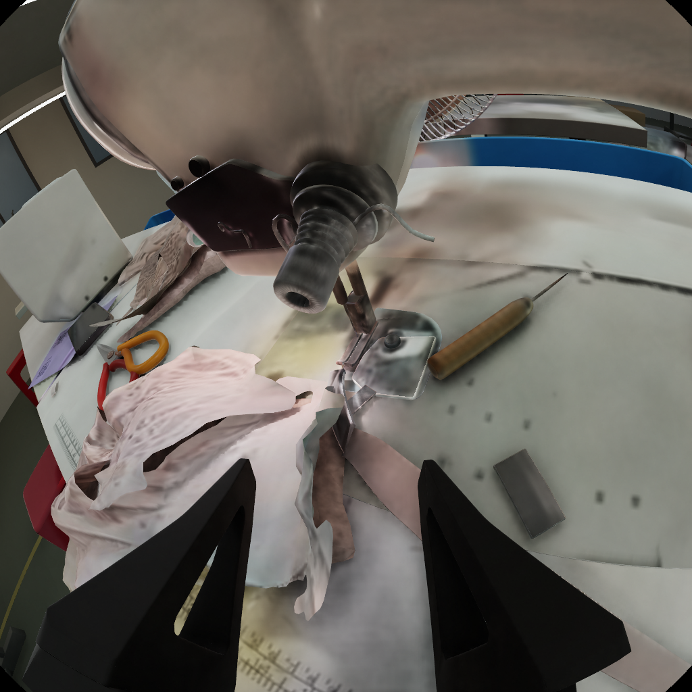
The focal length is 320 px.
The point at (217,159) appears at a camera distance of 8 cm.
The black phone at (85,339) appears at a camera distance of 36 cm.
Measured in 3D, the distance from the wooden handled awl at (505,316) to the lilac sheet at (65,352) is 59 cm.
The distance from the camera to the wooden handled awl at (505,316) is 16 cm.
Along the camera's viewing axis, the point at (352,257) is 10 cm out.
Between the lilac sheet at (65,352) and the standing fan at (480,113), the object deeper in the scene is the standing fan.
